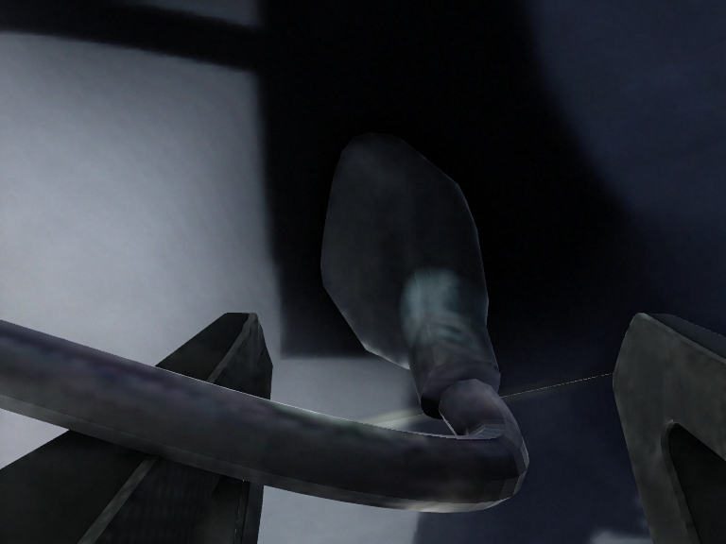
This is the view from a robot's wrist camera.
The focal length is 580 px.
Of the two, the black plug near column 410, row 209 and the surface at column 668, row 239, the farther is the surface at column 668, row 239.
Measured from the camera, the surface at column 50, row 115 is 0.087 m away.
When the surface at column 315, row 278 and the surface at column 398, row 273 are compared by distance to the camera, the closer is the surface at column 398, row 273.
